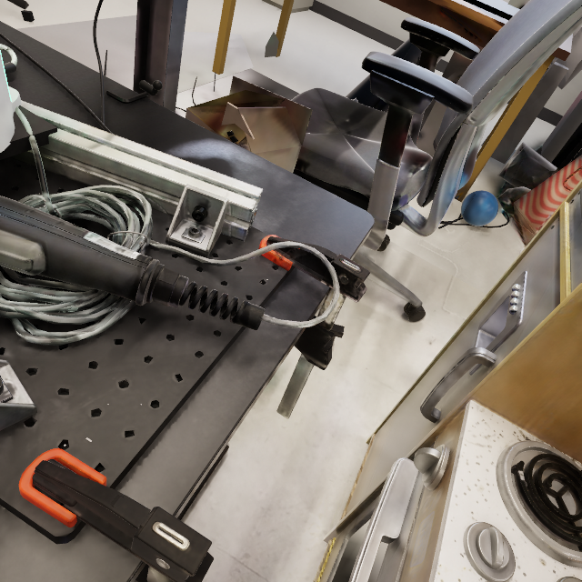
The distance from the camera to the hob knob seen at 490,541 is 44.9 cm.
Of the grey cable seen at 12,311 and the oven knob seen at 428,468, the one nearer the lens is the grey cable.
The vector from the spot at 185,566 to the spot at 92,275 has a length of 19.2 cm.
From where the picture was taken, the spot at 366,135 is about 134.2 cm away.
